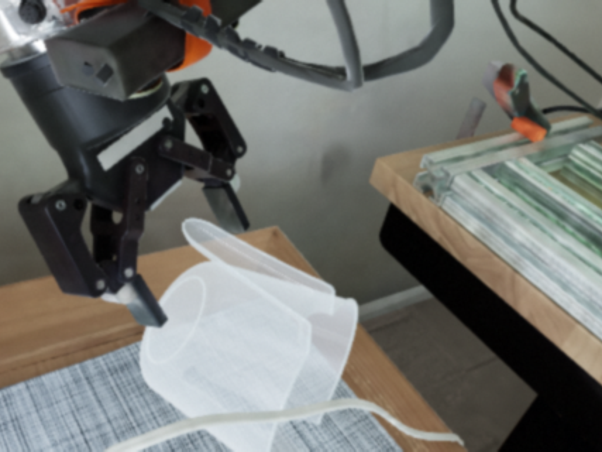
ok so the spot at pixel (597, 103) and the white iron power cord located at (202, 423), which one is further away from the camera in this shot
The spot at pixel (597, 103).
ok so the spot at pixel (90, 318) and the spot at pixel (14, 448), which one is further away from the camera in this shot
The spot at pixel (90, 318).
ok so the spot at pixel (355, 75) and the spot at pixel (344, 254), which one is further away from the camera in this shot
The spot at pixel (344, 254).
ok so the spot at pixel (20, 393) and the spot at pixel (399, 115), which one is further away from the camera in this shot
The spot at pixel (399, 115).
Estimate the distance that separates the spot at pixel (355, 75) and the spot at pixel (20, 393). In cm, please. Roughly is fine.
39 centimeters.
